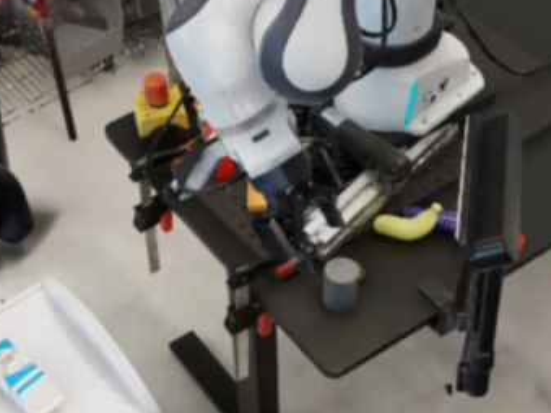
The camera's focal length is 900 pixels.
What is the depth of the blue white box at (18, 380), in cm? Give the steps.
Physical span ≈ 4.7 cm
Edges: (6, 393), (35, 364)
Span in pixels = √((35 - 6)² + (393 - 364)²) = 41 px
Depth = focal length × physical span / span in pixels = 900 × 4.7 / 41 = 103.2 cm
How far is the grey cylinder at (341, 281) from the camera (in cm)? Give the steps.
Physical span ≈ 7.1 cm
Edges: (341, 258), (341, 311)
Span in pixels = 311 - 258 = 53 px
Depth = focal length × physical span / span in pixels = 900 × 7.1 / 53 = 120.6 cm
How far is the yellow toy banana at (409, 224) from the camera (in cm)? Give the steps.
Physical span ≈ 8.2 cm
Edges: (377, 232), (436, 218)
Span in pixels = √((436 - 377)² + (232 - 218)²) = 61 px
Depth = focal length × physical span / span in pixels = 900 × 8.2 / 61 = 121.0 cm
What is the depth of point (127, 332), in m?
2.099
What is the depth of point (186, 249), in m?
2.244
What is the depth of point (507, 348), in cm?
196.4
